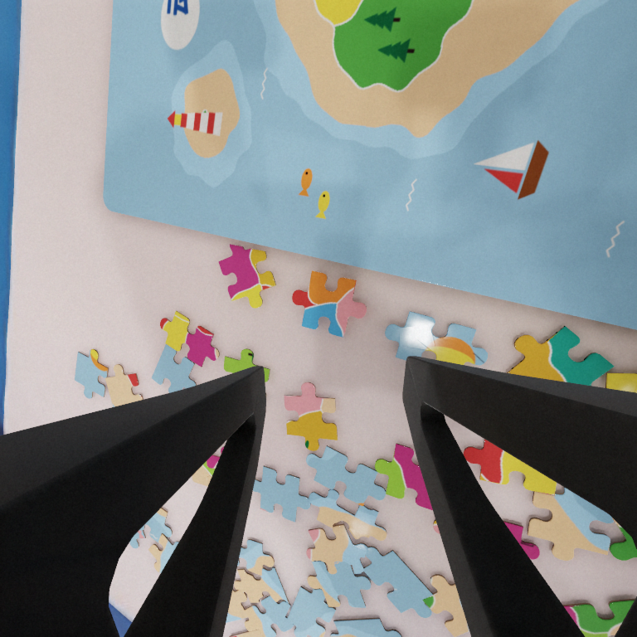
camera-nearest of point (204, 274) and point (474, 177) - Point (474, 177).
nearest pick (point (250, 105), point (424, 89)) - Point (424, 89).
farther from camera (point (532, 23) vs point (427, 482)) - Point (532, 23).
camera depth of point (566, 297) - 0.11 meters.
